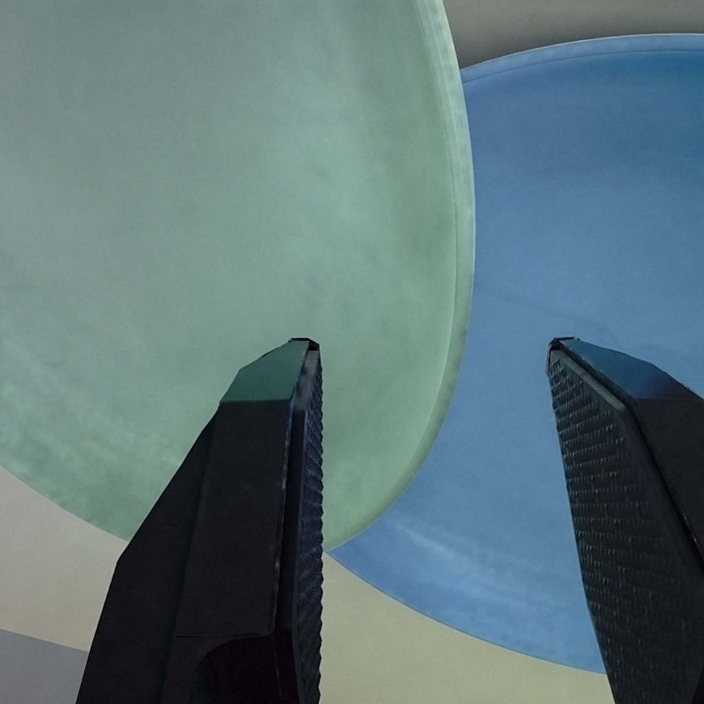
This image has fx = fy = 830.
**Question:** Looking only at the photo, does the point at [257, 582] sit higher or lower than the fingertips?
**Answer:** lower

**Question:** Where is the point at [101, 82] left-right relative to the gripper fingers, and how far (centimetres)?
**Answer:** 6.0 cm left

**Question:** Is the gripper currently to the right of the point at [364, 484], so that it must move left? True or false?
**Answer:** true

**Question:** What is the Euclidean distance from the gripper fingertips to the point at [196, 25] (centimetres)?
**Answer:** 7.6 cm

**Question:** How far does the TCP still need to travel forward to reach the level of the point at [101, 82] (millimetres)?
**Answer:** 73 mm

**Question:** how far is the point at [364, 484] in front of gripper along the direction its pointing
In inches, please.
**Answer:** 1.1 in

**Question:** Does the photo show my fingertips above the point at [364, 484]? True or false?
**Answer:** true

